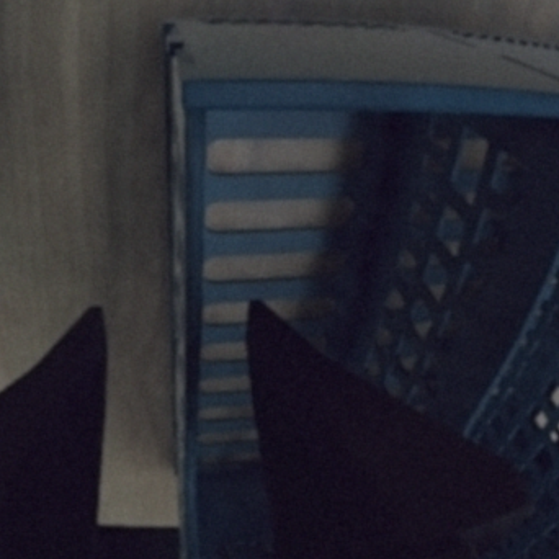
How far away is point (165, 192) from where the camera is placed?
165mm

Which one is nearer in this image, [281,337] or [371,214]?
[281,337]

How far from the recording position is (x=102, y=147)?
0.149 m

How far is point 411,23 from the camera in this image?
0.484ft

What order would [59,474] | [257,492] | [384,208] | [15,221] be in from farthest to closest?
[257,492] → [384,208] → [15,221] → [59,474]

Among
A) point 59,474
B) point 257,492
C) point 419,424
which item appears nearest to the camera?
point 419,424

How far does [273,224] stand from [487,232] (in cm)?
10.4

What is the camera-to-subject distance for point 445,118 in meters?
0.170

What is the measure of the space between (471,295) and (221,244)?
13.8 cm

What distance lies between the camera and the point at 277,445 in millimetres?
101

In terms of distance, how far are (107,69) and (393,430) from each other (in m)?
0.132

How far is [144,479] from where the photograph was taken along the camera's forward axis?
0.934 ft

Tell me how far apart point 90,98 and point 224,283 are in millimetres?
90

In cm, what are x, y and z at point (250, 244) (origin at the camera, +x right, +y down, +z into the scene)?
(-1.1, -1.3, 18.3)

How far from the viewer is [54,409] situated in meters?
0.064

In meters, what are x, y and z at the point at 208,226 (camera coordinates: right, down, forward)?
(-0.027, -0.020, 0.178)

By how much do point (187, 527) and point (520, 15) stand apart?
20.9 cm

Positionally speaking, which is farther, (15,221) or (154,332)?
(154,332)

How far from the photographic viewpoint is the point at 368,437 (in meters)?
0.061

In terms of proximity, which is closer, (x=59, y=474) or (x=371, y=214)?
(x=59, y=474)

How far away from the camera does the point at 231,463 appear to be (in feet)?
0.928

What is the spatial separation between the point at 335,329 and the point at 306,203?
0.225ft

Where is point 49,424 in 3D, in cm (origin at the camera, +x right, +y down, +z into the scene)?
(-3.1, 2.2, 6.1)
